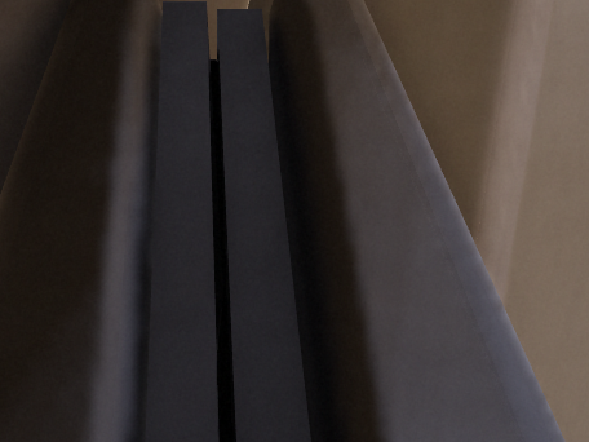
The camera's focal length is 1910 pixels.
<question>What's the distance between the point at (x=361, y=128) and the point at (x=364, y=230) (centimetres)? Digits only.</question>
<answer>0.9</answer>
<question>Who is nearer to the camera, the point at (x=587, y=7) or the point at (x=364, y=230)?</question>
<answer>point at (x=364, y=230)</answer>
<question>what's the real distance the point at (x=124, y=142) to the point at (x=332, y=102)
Measure in centimetres. Digits only.</question>
<answer>0.8</answer>
<question>What's the z-distance of the point at (x=124, y=142) from the camera (centimetres)? Digits only.</question>
<answer>6.8</answer>
<question>Distance of the point at (x=332, y=102) from the lens (centimetres)? Digits only.</question>
<answer>7.1</answer>
<question>Estimate the distance between the camera and the point at (x=522, y=184). Measure in centimetres. Digits only.</question>
<answer>11.3</answer>
